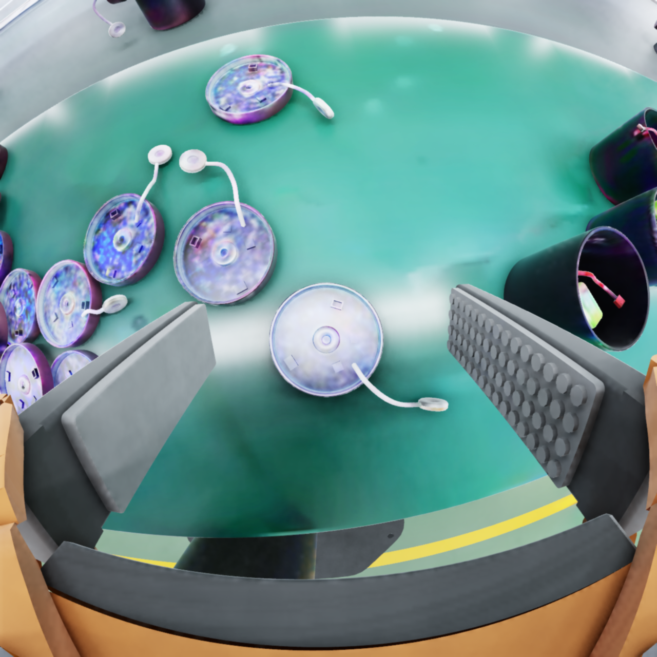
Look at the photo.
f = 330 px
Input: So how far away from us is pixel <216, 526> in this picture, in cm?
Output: In camera coordinates, pixel <216, 526> has a depth of 18.6 centimeters.
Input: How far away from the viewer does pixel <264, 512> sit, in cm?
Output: Pixel <264, 512> appears at a camera distance of 18.6 centimeters.
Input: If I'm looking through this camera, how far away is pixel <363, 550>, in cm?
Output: Relative to the camera, pixel <363, 550> sits at a depth of 58.3 centimeters.
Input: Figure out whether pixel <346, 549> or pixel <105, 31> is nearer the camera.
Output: Measured from the camera, the closer of pixel <105, 31> and pixel <346, 549> is pixel <105, 31>.
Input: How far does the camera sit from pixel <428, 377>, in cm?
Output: Looking through the camera, pixel <428, 377> is about 18.8 centimeters away.
